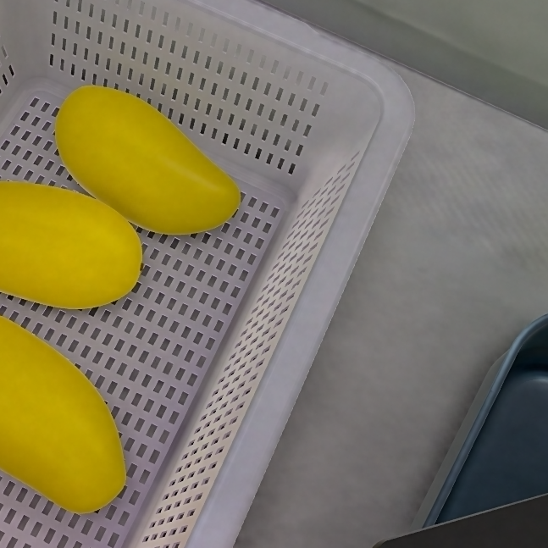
Operator: How far is the spot at pixel (x=188, y=153) from me, looking through this camera? Give it in millimeters. Just the number.
Robot: 522
Operator: What's the range from the camera to the spot at pixel (x=342, y=95)? Give it in millimeters. Just the number.
Robot: 510
Operator: Depth reading at the spot at pixel (x=391, y=325)? Give it in millimeters. Just the number.
Robot: 559
Operator: Which one is farther, camera-wise: the spot at pixel (x=397, y=467) or the spot at pixel (x=534, y=179)?
Robot: spot at pixel (x=534, y=179)
Operator: Find the depth of the spot at pixel (x=473, y=516). Give it in millimeters. Just the number.
Robot: 234
Operator: Give me the range from the camera to the spot at pixel (x=222, y=248). Give it in millimeters. Just the number.
Robot: 556
Operator: What's the spatial distance between the spot at pixel (x=222, y=248) and the spot at pixel (x=391, y=325)? Give it in millimeters. Just the number.
Robot: 110
